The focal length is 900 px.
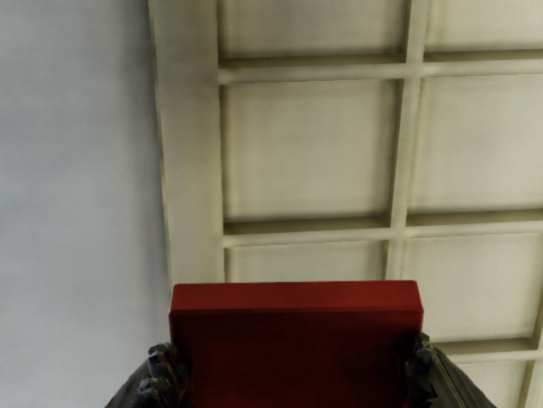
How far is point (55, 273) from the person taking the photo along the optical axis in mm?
157

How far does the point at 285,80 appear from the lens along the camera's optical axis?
0.131 m

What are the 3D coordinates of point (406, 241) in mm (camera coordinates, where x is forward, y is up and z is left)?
(154, -6, -23)

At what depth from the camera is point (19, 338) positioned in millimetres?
164

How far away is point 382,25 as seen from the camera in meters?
0.131

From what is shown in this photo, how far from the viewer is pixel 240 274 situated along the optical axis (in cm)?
15.6

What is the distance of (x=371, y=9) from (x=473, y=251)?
50 mm

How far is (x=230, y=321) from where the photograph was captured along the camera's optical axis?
0.302 feet

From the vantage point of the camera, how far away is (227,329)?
0.303 feet

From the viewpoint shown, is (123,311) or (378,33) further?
(123,311)

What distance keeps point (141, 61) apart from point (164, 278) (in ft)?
0.136

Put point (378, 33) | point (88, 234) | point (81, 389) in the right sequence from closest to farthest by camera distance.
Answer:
point (378, 33), point (88, 234), point (81, 389)

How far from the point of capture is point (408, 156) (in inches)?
5.50

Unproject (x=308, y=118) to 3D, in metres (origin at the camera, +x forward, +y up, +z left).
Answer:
(0.139, 0.013, -0.006)

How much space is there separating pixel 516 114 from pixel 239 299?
68 mm

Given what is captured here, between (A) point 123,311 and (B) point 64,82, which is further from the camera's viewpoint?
(A) point 123,311

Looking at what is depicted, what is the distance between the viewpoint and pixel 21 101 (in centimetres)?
13.7

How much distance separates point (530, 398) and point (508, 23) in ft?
0.255

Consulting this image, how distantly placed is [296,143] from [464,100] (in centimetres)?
2.7

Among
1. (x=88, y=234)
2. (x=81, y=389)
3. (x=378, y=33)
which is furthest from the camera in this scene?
(x=81, y=389)

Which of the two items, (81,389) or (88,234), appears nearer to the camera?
(88,234)

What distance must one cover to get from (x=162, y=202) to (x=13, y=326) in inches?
1.49

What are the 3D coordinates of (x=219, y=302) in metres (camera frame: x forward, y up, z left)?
(0.092, -0.010, 0.005)
